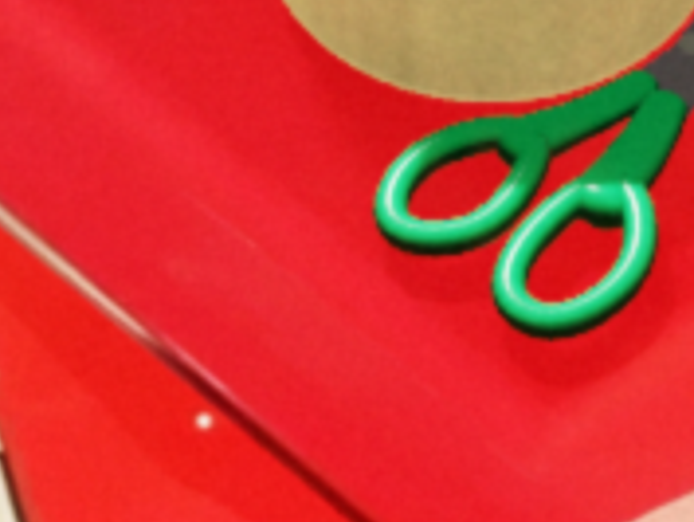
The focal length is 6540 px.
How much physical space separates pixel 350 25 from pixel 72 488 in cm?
11.2

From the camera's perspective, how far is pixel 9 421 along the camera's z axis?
1.238 metres

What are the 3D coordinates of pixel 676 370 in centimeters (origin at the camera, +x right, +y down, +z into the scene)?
(6.2, 2.1, 122.7)

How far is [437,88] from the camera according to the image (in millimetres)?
1271

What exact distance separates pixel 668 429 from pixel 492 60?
9.0 centimetres

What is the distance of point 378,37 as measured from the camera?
126.6 centimetres

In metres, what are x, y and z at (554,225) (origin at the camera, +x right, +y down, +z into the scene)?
(0.040, -0.007, 1.243)

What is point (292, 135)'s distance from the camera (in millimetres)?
1269

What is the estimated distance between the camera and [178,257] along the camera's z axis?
4.067ft

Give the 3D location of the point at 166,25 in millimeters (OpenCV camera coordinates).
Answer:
(-35, -46, 1286)

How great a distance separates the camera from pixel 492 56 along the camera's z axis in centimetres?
126.1

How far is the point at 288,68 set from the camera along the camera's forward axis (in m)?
1.279

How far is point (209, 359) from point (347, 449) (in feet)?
0.107

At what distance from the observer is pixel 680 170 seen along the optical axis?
1.263m

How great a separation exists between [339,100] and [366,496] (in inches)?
4.10

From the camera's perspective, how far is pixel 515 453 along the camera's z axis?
121.7 centimetres
